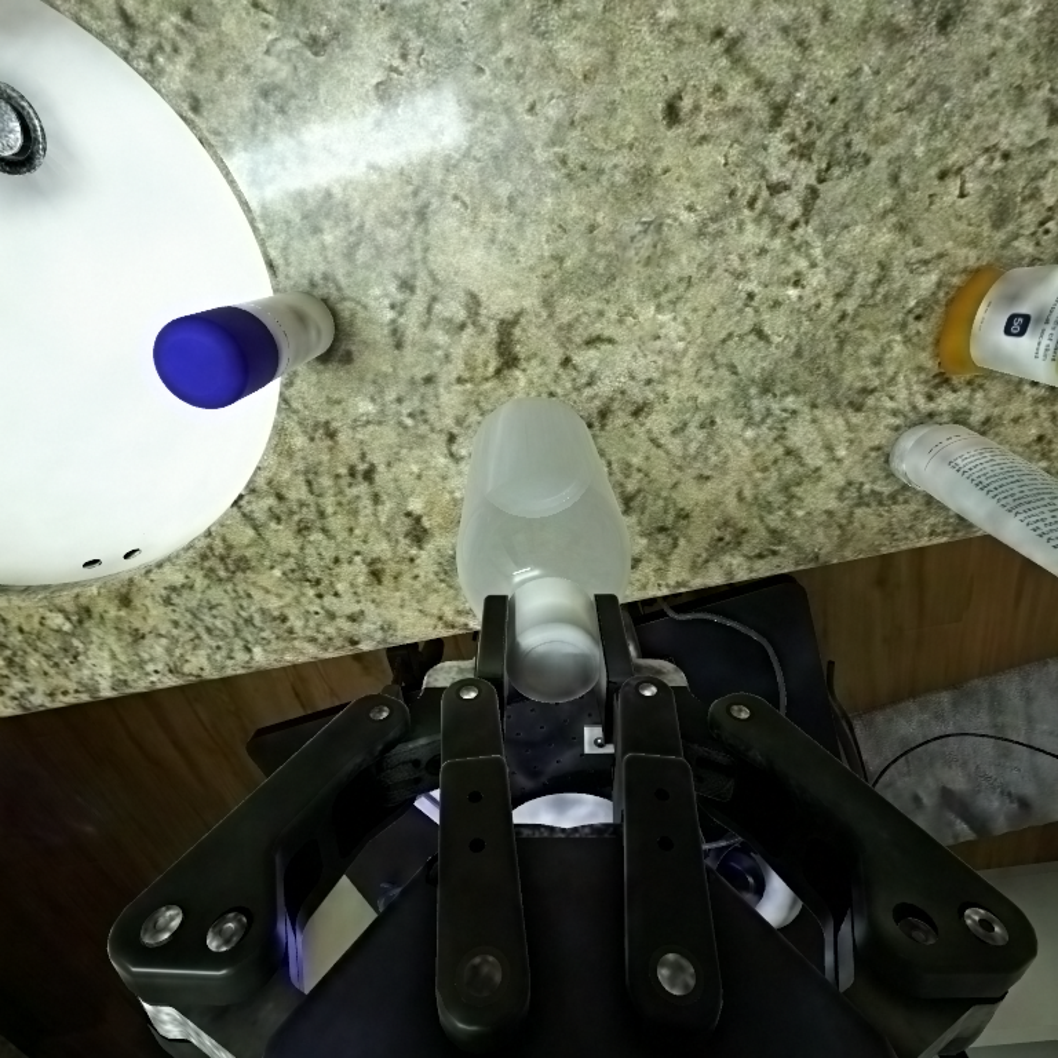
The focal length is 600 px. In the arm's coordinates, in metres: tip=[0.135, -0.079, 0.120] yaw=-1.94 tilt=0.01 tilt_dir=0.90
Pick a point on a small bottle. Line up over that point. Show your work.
Small bottle: pixel (303, 321)
Going straight down, the gripper lands at: (545, 462)
Offset right in the picture ~ -0.119 m
Offset up in the picture ~ 0.063 m
Picture right, in the arm's axes = (cos(yaw), sin(yaw)) = (cos(-1.94), sin(-1.94)) = (-0.361, -0.933)
Picture up, in the arm's axes = (-sin(yaw), cos(yaw)) = (0.933, -0.361)
Move = offset right * picture right + offset up * picture up = -0.119 * (-0.361, -0.933) + 0.063 * (0.933, -0.361) = (0.102, 0.088) m
Target = tip + move = (0.135, -0.079) + (0.102, 0.088) = (0.237, 0.009) m
Length of the move = sqrt(0.102**2 + 0.088**2) = 0.135 m
Already lined up (within 0.02 m)? 0.135 >= 0.02, so no
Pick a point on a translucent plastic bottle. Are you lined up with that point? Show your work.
Translucent plastic bottle: pixel (547, 518)
Going straight down, the gripper lands at: (545, 462)
Offset right in the picture ~ -0.002 m
Offset up in the picture ~ 0.026 m (as if seen from straight overhead; perspective puts the point's pixel below the landing spot)
Picture right, in the arm's axes = (cos(yaw), sin(yaw)) = (cos(-1.94), sin(-1.94)) = (-0.361, -0.933)
Picture up, in the arm's axes = (-sin(yaw), cos(yaw)) = (0.933, -0.361)
Move = offset right * picture right + offset up * picture up = -0.002 * (-0.361, -0.933) + 0.026 * (0.933, -0.361) = (0.025, -0.008) m
Target = tip + move = (0.135, -0.079) + (0.025, -0.008) = (0.160, -0.087) m
Length of the move = sqrt(0.025**2 + (-0.008)**2) = 0.026 m
Lined up (within 0.02 m)? 0.026 >= 0.02, so no
